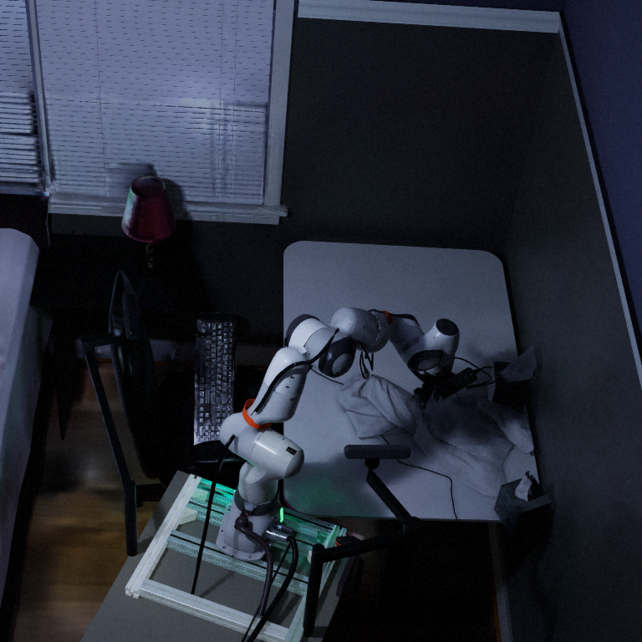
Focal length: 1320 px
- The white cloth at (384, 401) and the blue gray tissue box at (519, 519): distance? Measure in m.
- 0.59 metres
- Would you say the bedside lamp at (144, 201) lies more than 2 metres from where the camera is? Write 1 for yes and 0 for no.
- 1
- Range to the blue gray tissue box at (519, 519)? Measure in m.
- 3.89 metres
